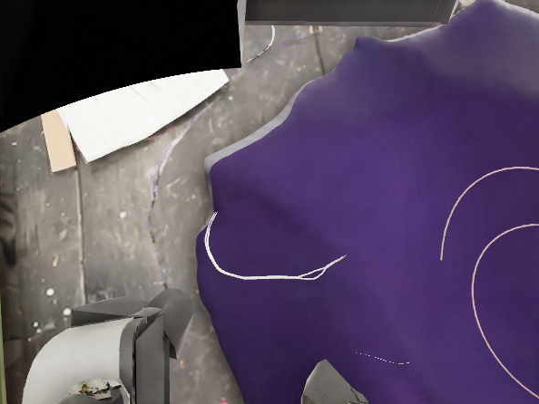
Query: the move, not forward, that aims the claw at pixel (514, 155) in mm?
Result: Right 92 mm, up 62 mm
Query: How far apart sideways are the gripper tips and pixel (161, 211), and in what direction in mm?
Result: Left 33 mm
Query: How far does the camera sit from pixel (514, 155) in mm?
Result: Around 201 mm
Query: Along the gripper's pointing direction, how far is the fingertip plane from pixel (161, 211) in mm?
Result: Around 73 mm
